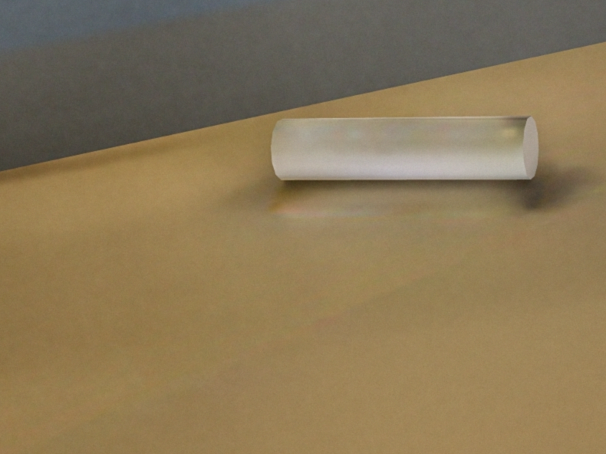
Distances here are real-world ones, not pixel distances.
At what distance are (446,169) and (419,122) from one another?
13 mm

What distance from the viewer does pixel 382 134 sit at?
486mm

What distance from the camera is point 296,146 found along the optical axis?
49.3 cm

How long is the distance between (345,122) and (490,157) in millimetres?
35

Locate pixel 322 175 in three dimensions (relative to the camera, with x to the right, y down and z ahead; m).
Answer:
(0.004, -0.012, 0.494)

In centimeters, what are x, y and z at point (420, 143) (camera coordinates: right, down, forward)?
(2.6, -1.8, 48.3)

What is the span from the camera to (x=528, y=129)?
18.87 inches

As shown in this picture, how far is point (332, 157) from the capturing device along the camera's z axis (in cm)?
49.0

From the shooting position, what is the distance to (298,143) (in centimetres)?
49.3

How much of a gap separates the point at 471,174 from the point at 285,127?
44 mm

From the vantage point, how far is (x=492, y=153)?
477 mm

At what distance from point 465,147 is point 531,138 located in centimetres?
1.5

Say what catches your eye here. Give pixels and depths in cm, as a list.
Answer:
- white cylinder (328, 146): 49.0 cm

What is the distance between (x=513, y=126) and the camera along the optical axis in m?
0.477

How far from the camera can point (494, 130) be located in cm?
47.8
